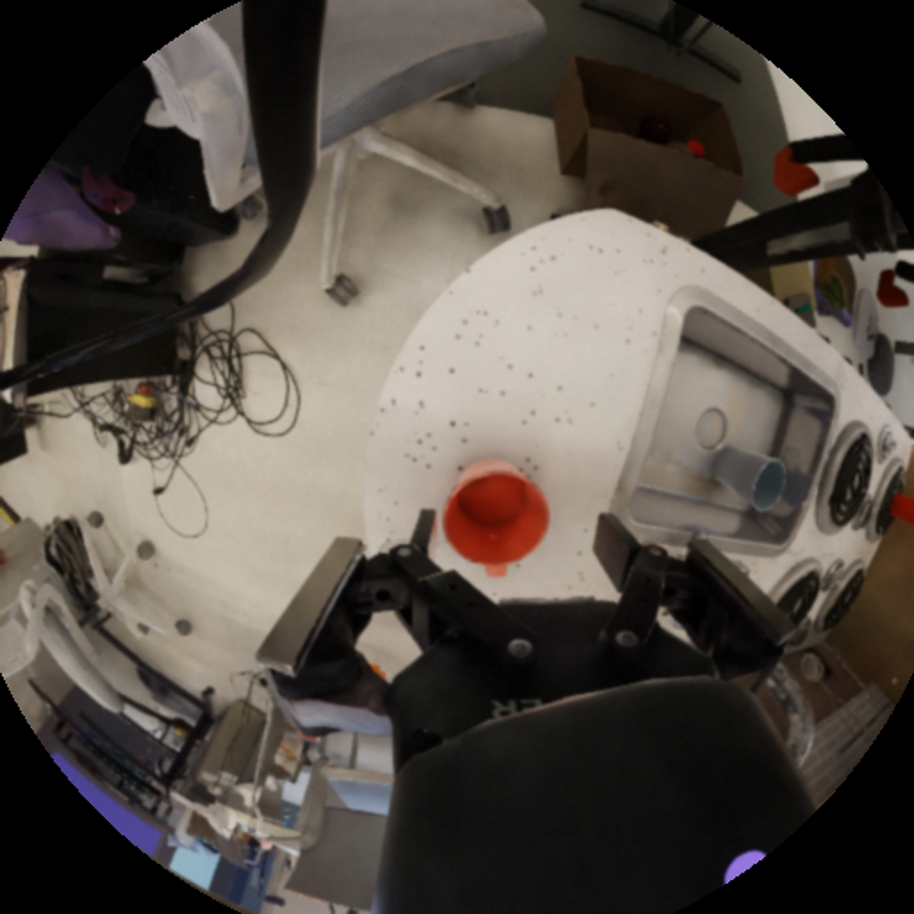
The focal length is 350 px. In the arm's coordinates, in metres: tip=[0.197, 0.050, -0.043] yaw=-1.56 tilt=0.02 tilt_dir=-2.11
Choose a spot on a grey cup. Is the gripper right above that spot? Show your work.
Grey cup: pixel (768, 486)
Going straight down, the gripper lands at: (505, 481)
Error right in the image ≈ 0.264 m
Error up in the image ≈ -0.014 m
Image right, in the arm's axes = (cos(yaw), sin(yaw)) = (cos(-1.56), sin(-1.56)) = (0.011, -1.000)
Image up, in the arm's axes = (-sin(yaw), cos(yaw)) = (1.000, 0.011)
Move = error right * image right + error up * image up = 0.264 * (0.011, -1.000) + (-0.014) * (1.000, 0.011) = (-0.011, -0.264) m
Target = tip + move = (0.197, 0.050) + (-0.011, -0.264) = (0.186, -0.214) m
Length of the move = sqrt((-0.011)^2 + (-0.264)^2) = 0.264 m
Lined up (within 0.02 m)? 0.264 >= 0.02, so no
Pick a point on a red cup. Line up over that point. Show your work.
Red cup: pixel (513, 509)
Going straight down, the gripper lands at: (505, 481)
Error right in the image ≈ 0.007 m
Error up in the image ≈ -0.019 m
Image right, in the arm's axes = (cos(yaw), sin(yaw)) = (cos(-1.56), sin(-1.56)) = (0.011, -1.000)
Image up, in the arm's axes = (-sin(yaw), cos(yaw)) = (1.000, 0.011)
Move = error right * image right + error up * image up = 0.007 * (0.011, -1.000) + (-0.019) * (1.000, 0.011) = (-0.019, -0.007) m
Target = tip + move = (0.197, 0.050) + (-0.019, -0.007) = (0.178, 0.043) m
Length of the move = sqrt((-0.019)^2 + (-0.007)^2) = 0.02025 m
Lined up before moving (within 0.02 m)? 0.02025 >= 0.02, so no
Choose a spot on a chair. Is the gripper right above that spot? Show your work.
Chair: pixel (395, 77)
Going straight down, the gripper lands at: (505, 481)
Error right in the image ≈ -0.095 m
Error up in the image ≈ 0.359 m
Image right, in the arm's axes = (cos(yaw), sin(yaw)) = (cos(-1.56), sin(-1.56)) = (0.011, -1.000)
Image up, in the arm's axes = (-sin(yaw), cos(yaw)) = (1.000, 0.011)
Move = error right * image right + error up * image up = -0.095 * (0.011, -1.000) + 0.359 * (1.000, 0.011) = (0.358, 0.099) m
Target = tip + move = (0.197, 0.050) + (0.358, 0.099) = (0.555, 0.149) m
Length of the move = sqrt(0.358^2 + 0.099^2) = 0.371 m
Lined up (within 0.02 m)? 0.371 >= 0.02, so no
